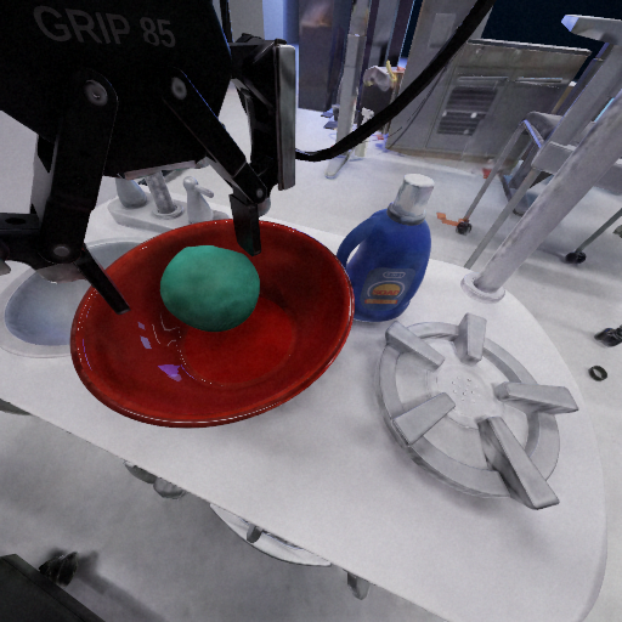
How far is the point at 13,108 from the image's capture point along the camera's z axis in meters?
0.070

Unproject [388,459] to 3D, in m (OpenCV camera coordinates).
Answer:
(0.052, 0.101, 0.163)

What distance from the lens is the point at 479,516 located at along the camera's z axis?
147mm

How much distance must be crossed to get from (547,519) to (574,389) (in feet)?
0.372

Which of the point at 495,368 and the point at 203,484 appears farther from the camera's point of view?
the point at 495,368

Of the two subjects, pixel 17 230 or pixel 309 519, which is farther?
pixel 309 519

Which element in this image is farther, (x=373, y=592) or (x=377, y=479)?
(x=373, y=592)

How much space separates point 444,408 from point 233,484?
0.145m

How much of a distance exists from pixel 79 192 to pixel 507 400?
26.5cm

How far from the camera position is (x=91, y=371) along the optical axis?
4.36 inches

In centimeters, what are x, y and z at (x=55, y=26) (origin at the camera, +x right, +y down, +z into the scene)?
(-7.0, -7.8, 6.6)

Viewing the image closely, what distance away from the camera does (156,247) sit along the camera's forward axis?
17.4 cm

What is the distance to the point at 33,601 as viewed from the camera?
338mm

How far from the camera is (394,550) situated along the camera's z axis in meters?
0.135

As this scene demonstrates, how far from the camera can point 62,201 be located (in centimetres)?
8.3

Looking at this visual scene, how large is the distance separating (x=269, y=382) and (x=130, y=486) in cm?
56.0

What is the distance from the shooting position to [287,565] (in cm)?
42.9
